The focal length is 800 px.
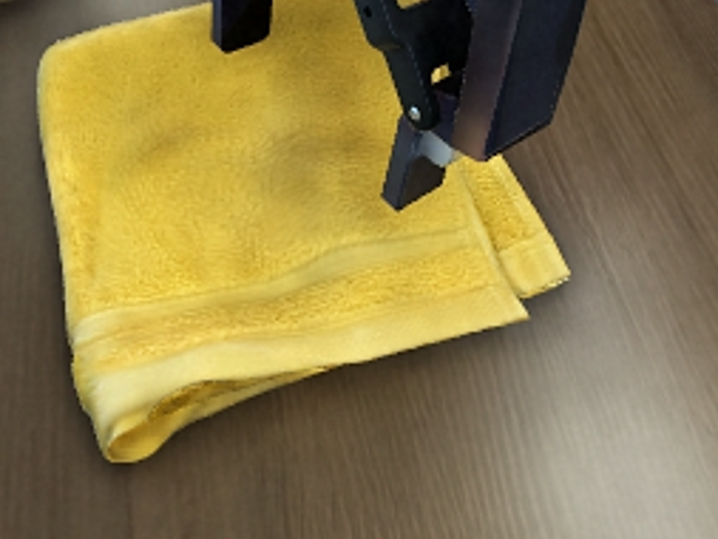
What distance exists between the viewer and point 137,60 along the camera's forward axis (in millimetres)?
317

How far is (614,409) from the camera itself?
0.274 m

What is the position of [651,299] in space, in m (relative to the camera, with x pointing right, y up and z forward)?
(0.107, -0.010, 0.294)

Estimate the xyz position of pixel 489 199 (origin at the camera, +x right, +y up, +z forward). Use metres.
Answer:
(0.050, 0.027, 0.302)

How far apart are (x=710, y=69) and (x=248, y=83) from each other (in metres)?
0.206

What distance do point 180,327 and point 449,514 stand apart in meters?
0.104

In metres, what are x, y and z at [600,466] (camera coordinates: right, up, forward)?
(0.078, -0.063, 0.264)

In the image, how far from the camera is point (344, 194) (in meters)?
0.287

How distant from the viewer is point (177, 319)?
0.881 ft

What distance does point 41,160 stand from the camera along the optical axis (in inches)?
13.00

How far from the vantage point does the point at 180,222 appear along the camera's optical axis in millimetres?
292

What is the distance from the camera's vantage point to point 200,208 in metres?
0.297

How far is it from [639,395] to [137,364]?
166 mm

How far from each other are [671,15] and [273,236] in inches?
8.79

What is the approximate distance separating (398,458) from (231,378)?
61mm

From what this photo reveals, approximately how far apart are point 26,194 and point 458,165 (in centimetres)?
17.1

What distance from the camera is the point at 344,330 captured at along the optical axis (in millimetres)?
264

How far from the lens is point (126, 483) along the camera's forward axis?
0.870ft
